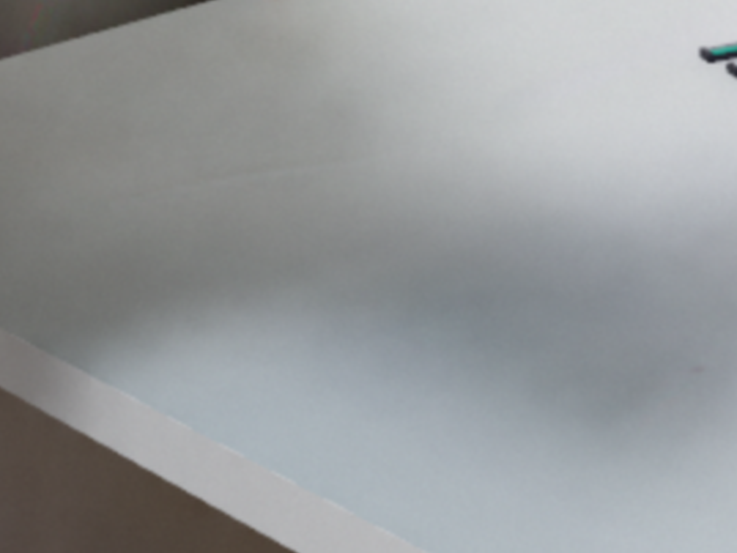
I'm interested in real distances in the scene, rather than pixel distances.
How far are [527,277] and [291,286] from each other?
84mm

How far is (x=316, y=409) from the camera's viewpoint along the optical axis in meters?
0.825

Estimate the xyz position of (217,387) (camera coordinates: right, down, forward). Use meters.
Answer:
(-0.049, 0.036, 0.849)

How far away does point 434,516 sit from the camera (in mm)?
748

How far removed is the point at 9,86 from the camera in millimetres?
1181

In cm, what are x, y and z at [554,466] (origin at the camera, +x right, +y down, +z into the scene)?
(5.5, 5.7, 76.8)

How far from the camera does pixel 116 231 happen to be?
3.260 feet

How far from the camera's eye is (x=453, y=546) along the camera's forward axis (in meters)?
0.730

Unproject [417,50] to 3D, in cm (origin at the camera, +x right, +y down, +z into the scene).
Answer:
(2.2, -10.2, 116.8)

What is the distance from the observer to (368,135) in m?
1.066

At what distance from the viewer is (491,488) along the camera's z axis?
0.760m

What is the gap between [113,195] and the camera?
1031 mm

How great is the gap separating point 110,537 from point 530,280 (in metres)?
0.437

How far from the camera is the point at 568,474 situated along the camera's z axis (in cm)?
76.2
